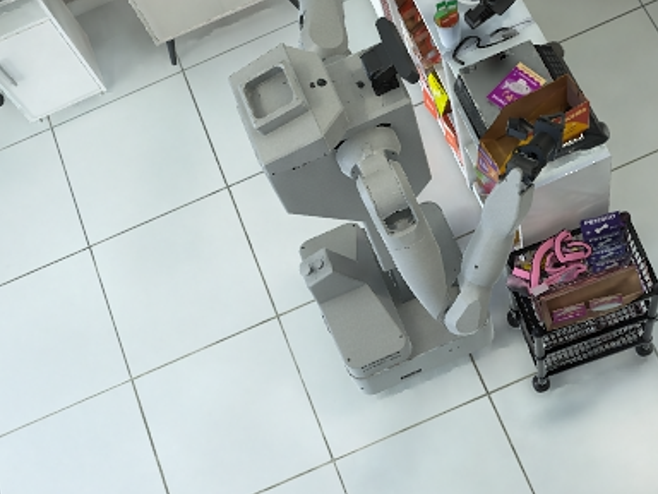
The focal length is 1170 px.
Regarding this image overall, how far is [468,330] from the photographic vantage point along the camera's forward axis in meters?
2.937

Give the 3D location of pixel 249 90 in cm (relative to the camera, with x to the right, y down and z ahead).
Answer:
(-18.3, -36.1, 269.7)

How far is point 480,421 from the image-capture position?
3.882 meters

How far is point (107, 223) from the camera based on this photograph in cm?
446.1

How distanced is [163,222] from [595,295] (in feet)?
5.702

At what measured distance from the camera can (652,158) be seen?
412.4 centimetres

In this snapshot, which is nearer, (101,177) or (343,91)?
(343,91)

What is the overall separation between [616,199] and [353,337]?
1129 millimetres

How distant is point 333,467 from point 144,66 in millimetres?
1828

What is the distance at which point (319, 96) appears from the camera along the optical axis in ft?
8.721

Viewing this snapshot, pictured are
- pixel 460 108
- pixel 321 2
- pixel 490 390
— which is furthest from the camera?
pixel 490 390

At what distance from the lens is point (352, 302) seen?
3.634 m

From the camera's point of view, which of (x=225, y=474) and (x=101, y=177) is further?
(x=101, y=177)

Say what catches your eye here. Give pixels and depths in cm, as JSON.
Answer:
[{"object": "pink pet harness", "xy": [562, 268], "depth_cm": 339.2}, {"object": "black wheeled basket trolley", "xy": [643, 318], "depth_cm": 355.3}, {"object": "dark blue packet", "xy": [590, 223], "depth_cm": 344.0}, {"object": "cardboard box", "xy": [624, 280], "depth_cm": 341.9}]

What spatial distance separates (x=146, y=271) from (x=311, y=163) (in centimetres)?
171.2

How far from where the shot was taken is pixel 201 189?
14.562 ft

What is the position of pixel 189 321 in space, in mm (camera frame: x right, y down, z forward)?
(-505, 270, 4235)

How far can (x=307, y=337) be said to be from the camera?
412.2 centimetres
